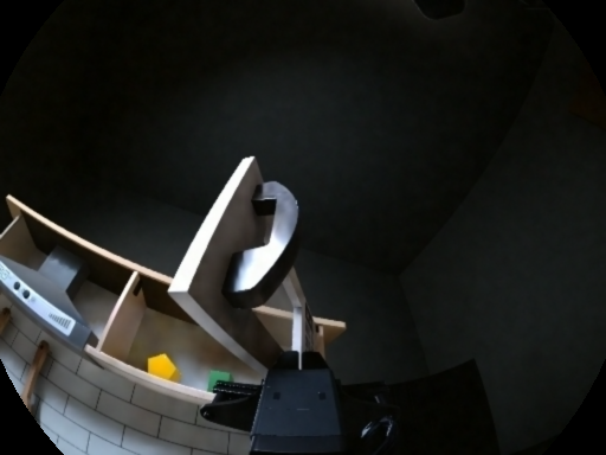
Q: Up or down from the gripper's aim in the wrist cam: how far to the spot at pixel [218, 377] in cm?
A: The spot at pixel [218, 377] is 9.5 cm down.
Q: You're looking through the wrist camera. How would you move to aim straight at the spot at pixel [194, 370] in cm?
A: Move 16.5 cm to the left and 12.0 cm down to align with the spot at pixel [194, 370].
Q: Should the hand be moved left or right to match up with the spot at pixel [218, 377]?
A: Looks like left.
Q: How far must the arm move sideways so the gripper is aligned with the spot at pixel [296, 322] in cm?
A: That's 0.5 cm to the left.
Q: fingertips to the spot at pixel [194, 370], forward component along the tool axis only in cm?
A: 13.5 cm forward.
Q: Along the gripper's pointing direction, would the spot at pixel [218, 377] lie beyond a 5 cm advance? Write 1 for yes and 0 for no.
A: 1
